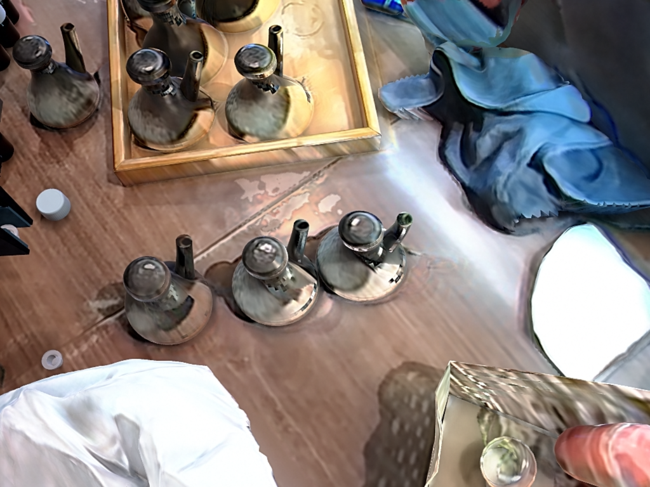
I'm wondering how far the small clear cup at x=499, y=465 is from the dark pot at x=165, y=286. I need it in cm.
30.5 cm
Tell me how far into the scene the dark pot at x=165, y=286 sits, measured from the camera. I need it in cm.
48.7 cm
Tell me which of the small clear cup at x=499, y=465 and pixel x=301, y=52 is more distant from the lens.
pixel x=301, y=52
What is the true 3D distance from the flat white sheet at x=567, y=293 to the blue cloth at x=545, y=167 in cm?
11.4 cm
So how far away from us is pixel x=464, y=425 in this picture in cm?
53.1 cm
Checking: how far is pixel x=301, y=52 from pixel x=453, y=41 in cm?
15.9 cm
